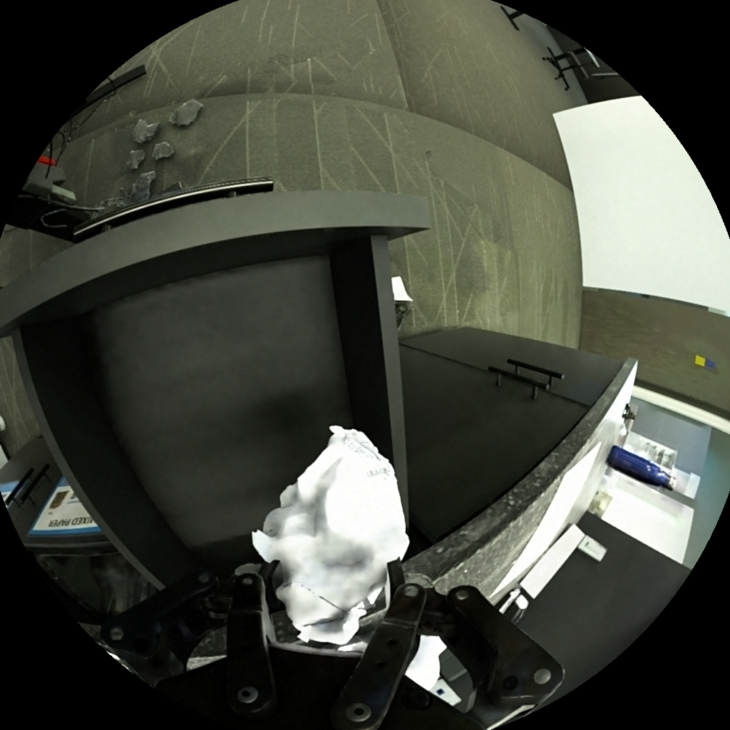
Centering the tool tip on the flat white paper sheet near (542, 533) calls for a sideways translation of 30.5cm right.
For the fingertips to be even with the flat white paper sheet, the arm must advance 19.5cm.
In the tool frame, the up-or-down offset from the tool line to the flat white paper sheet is 16.3cm down.
